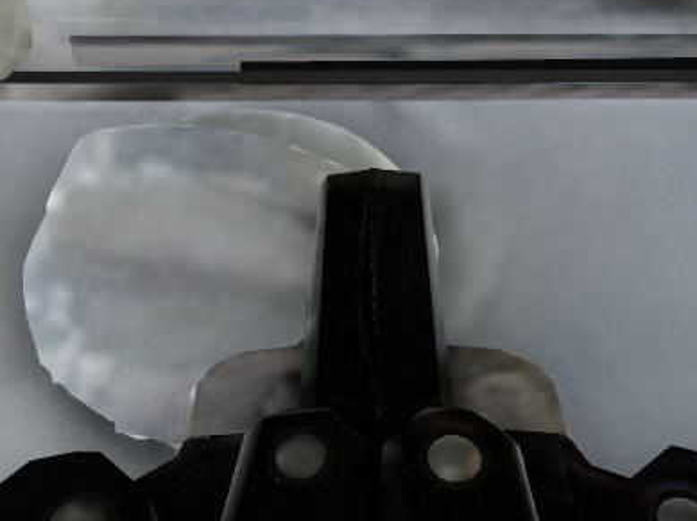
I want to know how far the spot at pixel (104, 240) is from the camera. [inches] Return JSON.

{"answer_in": 5.7}

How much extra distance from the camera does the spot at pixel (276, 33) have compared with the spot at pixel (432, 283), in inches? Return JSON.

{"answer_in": 4.2}

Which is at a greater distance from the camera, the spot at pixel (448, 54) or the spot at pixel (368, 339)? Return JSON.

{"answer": "spot at pixel (448, 54)"}

